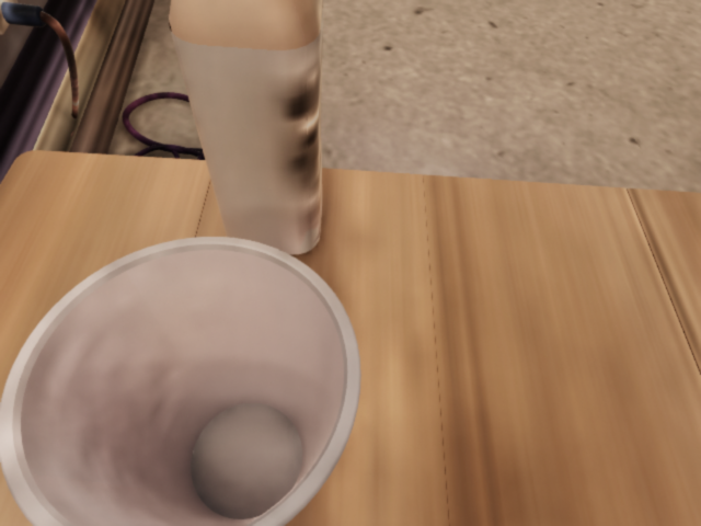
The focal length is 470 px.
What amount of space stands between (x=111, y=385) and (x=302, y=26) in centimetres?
15.4

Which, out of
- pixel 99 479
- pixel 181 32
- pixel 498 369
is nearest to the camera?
pixel 99 479

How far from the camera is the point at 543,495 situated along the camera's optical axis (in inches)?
9.41

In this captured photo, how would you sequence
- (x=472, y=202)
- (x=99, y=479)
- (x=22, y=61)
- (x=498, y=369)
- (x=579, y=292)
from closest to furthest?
1. (x=99, y=479)
2. (x=498, y=369)
3. (x=579, y=292)
4. (x=472, y=202)
5. (x=22, y=61)

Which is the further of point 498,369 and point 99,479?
point 498,369

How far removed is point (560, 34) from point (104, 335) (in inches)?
59.13

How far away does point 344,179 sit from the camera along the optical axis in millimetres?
353

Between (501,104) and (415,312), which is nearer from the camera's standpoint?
(415,312)

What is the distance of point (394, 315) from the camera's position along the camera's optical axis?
0.958 feet

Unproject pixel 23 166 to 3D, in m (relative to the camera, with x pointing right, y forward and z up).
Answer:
(-0.239, 0.344, 0.071)

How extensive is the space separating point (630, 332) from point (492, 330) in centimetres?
8.8

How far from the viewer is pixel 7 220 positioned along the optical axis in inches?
12.43

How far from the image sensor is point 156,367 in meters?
0.191

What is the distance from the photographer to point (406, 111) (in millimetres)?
1102

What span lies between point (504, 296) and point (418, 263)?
0.059m

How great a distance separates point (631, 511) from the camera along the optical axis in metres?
0.237

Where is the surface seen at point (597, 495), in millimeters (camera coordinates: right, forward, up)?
(126, 240, -119)

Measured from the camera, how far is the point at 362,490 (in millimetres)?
236

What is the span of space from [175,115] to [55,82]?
0.776 ft

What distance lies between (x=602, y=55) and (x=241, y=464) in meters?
1.441

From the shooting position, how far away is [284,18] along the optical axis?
0.181 meters

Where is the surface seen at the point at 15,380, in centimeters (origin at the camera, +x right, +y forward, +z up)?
(-9.3, 13.0, -3.3)
